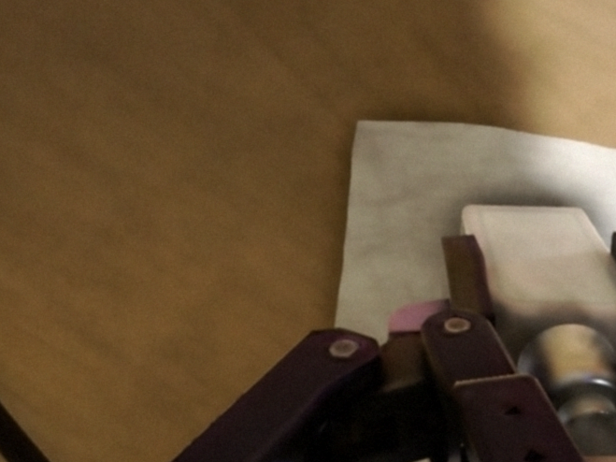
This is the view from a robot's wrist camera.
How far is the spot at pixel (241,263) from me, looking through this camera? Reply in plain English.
Approximately 0.213 m.
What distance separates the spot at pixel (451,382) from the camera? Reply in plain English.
Roughly 0.109 m from the viewpoint.
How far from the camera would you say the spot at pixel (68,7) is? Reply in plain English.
I'd say 0.191 m.
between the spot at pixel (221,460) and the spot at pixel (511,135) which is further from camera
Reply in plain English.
The spot at pixel (511,135) sits farther back.
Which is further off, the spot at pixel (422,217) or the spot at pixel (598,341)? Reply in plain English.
The spot at pixel (422,217), it's more distant.
